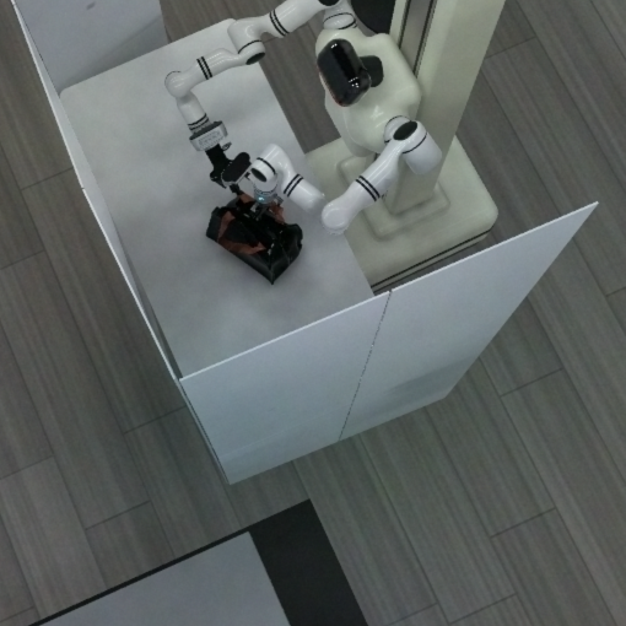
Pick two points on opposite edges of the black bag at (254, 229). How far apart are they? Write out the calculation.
Real size ≈ 26.4 cm
Opposite edges: (222, 206), (295, 259)
Apparent size = sqrt((295 - 222)^2 + (259 - 206)^2) = 90 px
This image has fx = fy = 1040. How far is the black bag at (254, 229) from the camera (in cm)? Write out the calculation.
Distance from the camera = focal length * real size / apparent size = 1040 * 26.4 / 90 = 305.1 cm
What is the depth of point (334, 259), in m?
2.97
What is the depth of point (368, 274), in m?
3.42
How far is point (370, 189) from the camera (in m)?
2.43
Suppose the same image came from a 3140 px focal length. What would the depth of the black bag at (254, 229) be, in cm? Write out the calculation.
Distance from the camera = focal length * real size / apparent size = 3140 * 26.4 / 90 = 921.1 cm
